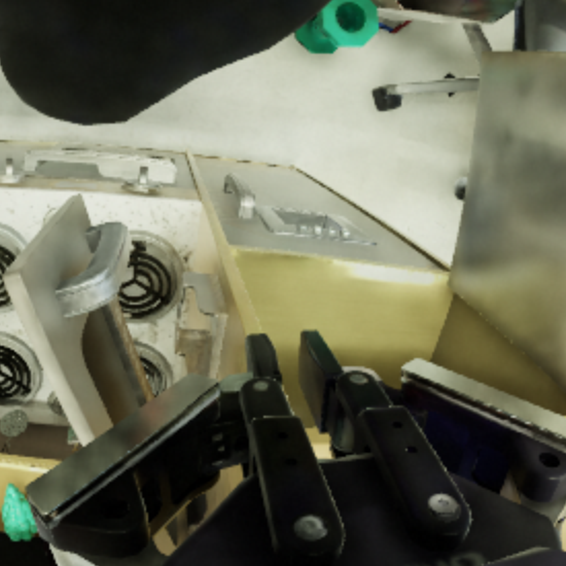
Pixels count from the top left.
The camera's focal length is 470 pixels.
Which is farther out, the microwave door at <99, 387> or the surface at <480, 369>? Answer in a sentence.
Answer:
Between the microwave door at <99, 387> and the surface at <480, 369>, the greater distance from the camera belongs to the surface at <480, 369>.
Work out how far the surface at <453, 270> is from the camera's viewpoint. I need it in meters. A rough figure will do. Answer in a sentence.
Answer:
In this image, the depth of the surface at <453, 270> is roughly 0.48 m.
How far is the surface at <77, 523> from me, looking through this camera, in meters? A rough figure will do. Answer in a sentence.
Answer:
The surface at <77, 523> is at a depth of 0.07 m.
How far do you reckon the surface at <480, 369> is from the microwave door at <99, 387>, in meters? A rough figure will do. Answer in a sentence.
Answer:
The vector from the surface at <480, 369> to the microwave door at <99, 387> has a length of 0.36 m.
What depth would a depth sensor at the camera report for the surface at <311, 276>, in meters? A rough figure will do. Answer in a sentence.
Answer:
The surface at <311, 276> sits 0.46 m from the camera.
How far back from the surface at <147, 19> is the surface at <558, 91> along the optical axis, in meters? A rough figure will do. Answer in a sentence.
Answer:
The range offset of the surface at <558, 91> beyond the surface at <147, 19> is 0.29 m.
